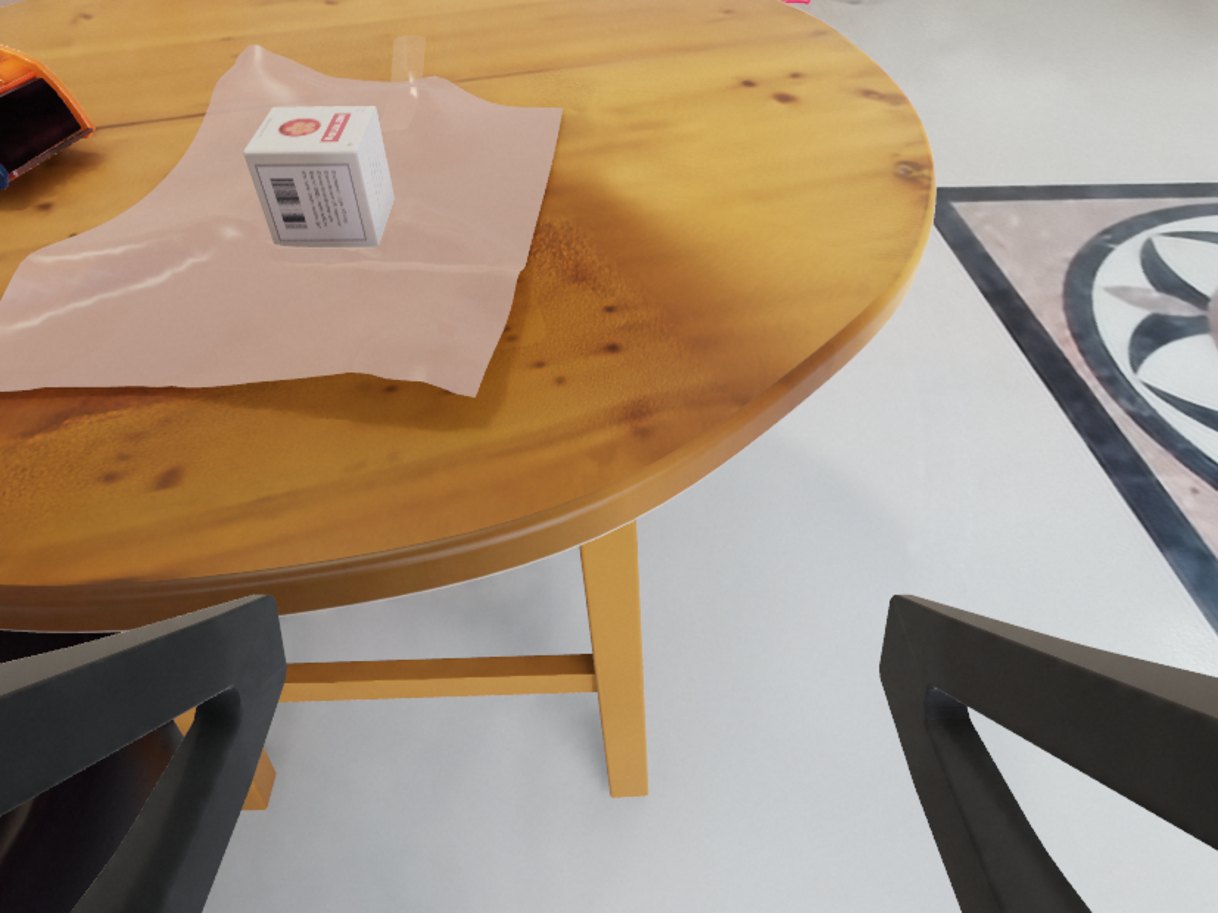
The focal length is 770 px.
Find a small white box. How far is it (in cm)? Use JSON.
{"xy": [336, 159], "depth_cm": 30.0}
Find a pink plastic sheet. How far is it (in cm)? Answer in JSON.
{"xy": [223, 296], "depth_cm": 30.1}
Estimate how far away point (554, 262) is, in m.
0.325
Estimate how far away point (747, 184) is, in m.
0.371
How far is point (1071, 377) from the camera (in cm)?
111.7
